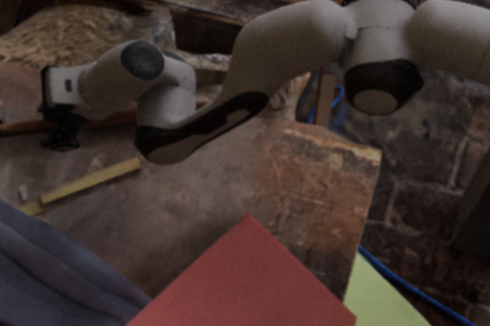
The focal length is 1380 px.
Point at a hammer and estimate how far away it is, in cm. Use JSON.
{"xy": [23, 126], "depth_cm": 244.5}
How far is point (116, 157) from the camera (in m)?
2.44
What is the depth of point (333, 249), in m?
2.38
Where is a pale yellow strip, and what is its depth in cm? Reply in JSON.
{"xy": [93, 179], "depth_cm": 242.9}
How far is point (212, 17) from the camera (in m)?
2.52
